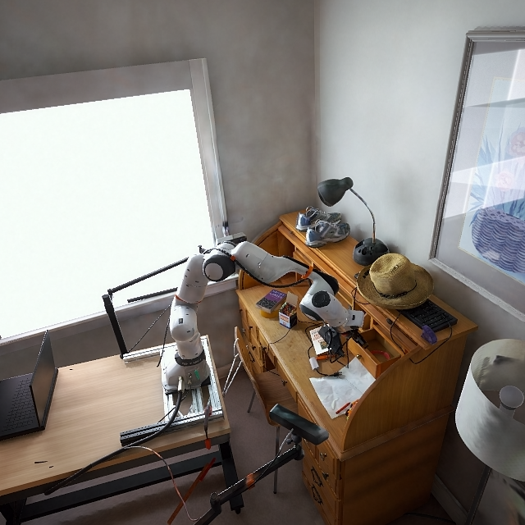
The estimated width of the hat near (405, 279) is 0.2 m.
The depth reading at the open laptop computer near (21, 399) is 1.8 m.
